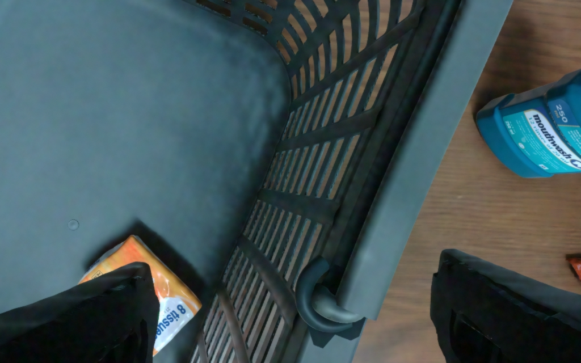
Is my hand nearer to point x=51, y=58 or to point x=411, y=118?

point x=411, y=118

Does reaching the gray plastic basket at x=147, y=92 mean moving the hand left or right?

left

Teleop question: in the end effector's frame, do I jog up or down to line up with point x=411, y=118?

up

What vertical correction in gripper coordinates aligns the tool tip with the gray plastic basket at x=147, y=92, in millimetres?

down by 32

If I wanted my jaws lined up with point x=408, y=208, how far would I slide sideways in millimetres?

right by 32

